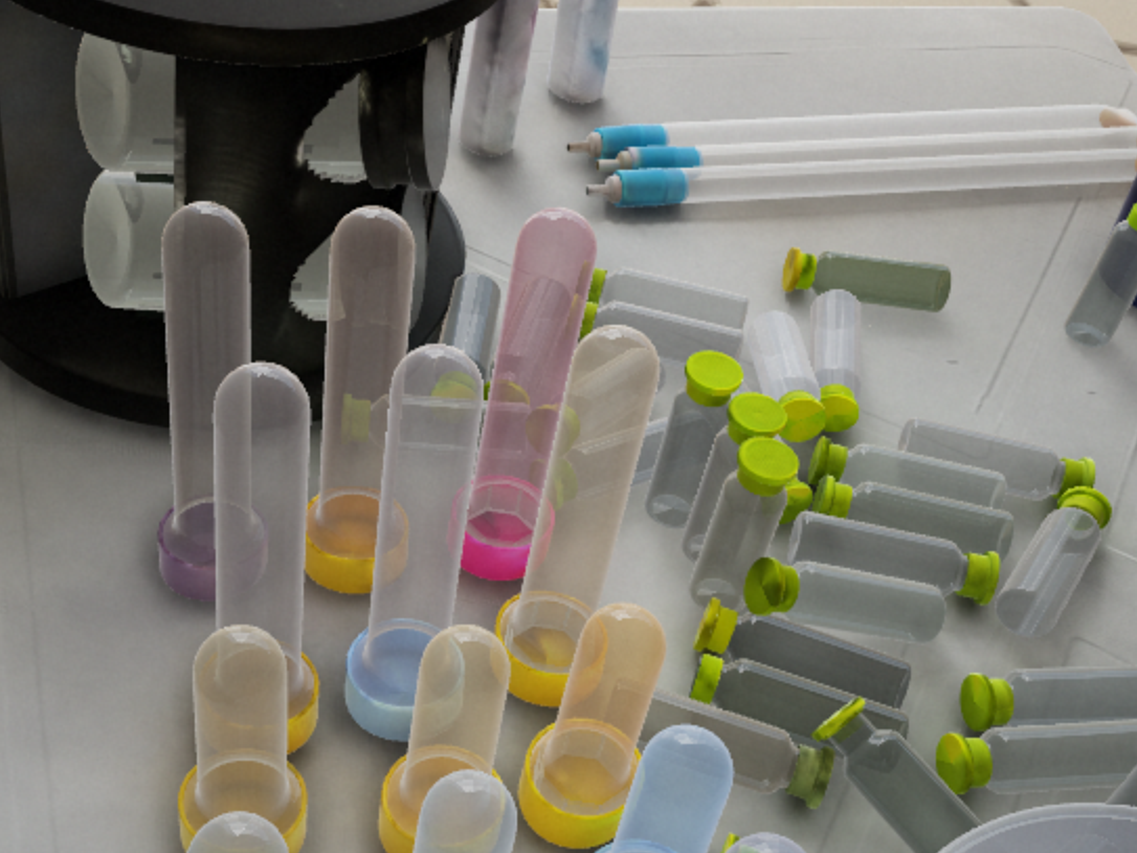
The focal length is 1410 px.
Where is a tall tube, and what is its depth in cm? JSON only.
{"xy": [558, 560], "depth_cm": 37.0}
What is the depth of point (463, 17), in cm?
39.3
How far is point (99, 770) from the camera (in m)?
0.377
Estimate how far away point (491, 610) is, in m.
0.431
